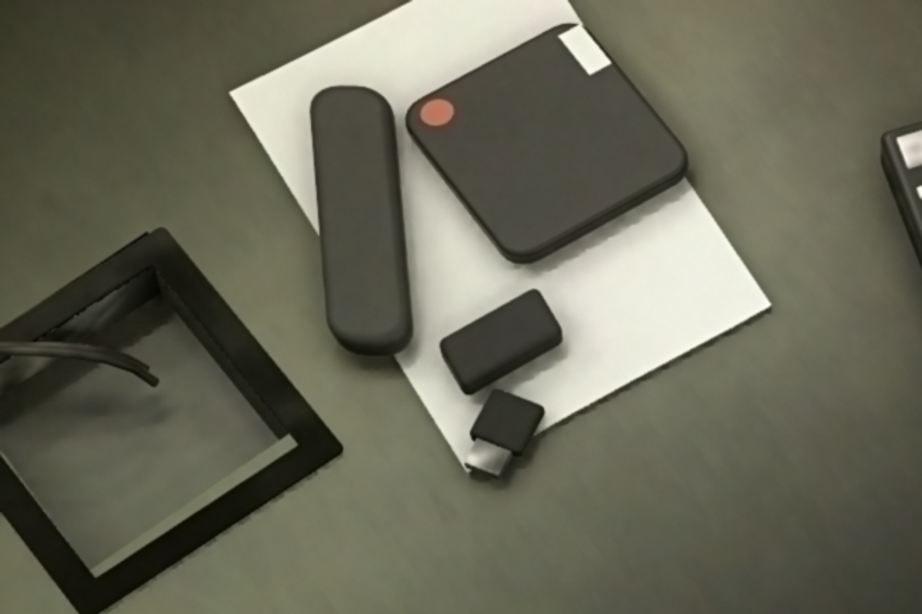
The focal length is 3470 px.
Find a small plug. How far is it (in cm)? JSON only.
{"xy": [508, 436], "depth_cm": 131.7}
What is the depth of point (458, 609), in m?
1.301
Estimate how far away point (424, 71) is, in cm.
138.5
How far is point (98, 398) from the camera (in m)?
1.366
